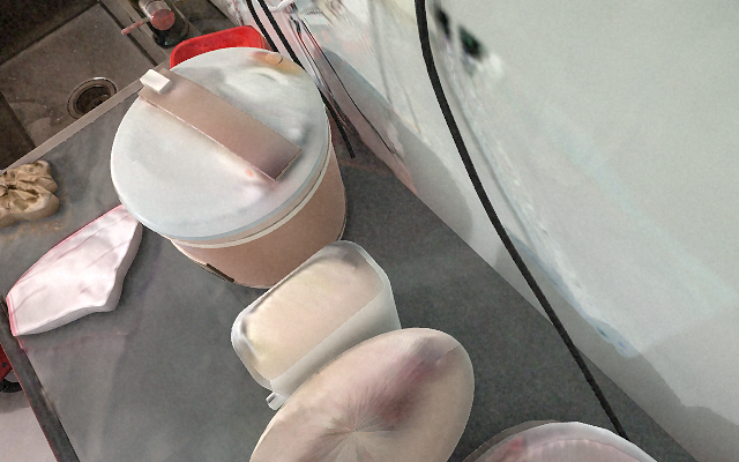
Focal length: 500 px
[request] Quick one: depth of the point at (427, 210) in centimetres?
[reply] It's about 68.8 cm away.
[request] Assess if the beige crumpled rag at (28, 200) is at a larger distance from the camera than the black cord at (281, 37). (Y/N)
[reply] Y.
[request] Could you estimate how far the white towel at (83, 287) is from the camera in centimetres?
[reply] The camera is 67.4 cm from the white towel at (83, 287).
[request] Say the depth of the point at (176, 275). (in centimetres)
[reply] Depth: 69.3 cm.
